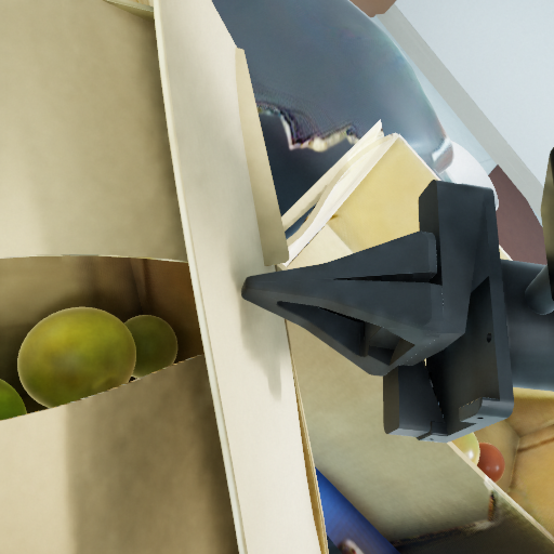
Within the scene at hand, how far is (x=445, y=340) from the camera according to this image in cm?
26.0

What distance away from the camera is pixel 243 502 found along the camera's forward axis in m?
0.229

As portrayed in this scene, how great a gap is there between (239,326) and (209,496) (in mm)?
87

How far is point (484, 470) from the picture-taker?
0.668 metres

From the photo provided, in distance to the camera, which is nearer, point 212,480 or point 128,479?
point 128,479

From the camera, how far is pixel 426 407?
0.288 metres

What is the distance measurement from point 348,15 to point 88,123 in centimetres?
86.6

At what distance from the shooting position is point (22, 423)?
0.227 m

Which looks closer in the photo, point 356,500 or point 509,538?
point 509,538

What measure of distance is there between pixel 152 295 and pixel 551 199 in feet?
0.863

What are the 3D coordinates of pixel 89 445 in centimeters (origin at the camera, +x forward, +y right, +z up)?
(24.8, -7.1, -6.4)

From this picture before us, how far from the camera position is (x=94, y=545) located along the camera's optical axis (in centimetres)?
24.6

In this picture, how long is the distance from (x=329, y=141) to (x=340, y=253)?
147 mm

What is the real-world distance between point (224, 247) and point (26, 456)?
0.355 ft

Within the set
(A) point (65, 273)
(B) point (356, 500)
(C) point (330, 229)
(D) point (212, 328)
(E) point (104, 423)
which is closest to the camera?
(D) point (212, 328)

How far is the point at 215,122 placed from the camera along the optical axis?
297 mm

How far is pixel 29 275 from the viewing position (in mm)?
365

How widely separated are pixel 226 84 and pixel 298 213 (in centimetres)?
19.8

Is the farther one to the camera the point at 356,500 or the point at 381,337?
the point at 356,500

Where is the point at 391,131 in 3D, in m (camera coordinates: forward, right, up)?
(0.890, 0.155, 0.197)

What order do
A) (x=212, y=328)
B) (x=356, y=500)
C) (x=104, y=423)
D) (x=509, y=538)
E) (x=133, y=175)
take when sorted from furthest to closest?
(x=356, y=500), (x=509, y=538), (x=133, y=175), (x=104, y=423), (x=212, y=328)

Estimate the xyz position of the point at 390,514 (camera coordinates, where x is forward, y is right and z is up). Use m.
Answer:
(0.558, 0.096, -0.201)

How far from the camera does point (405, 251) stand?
0.266 meters
